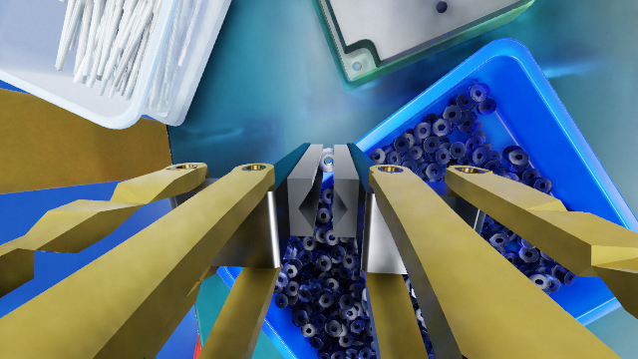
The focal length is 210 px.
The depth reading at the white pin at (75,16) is 6 in.
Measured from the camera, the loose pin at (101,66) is 7 in away.
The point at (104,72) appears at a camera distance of 7 in.
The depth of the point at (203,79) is 8 in.
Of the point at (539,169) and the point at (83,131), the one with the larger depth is the point at (83,131).
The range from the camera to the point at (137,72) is 7 in.
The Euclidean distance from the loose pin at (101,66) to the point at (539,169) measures 15 in.
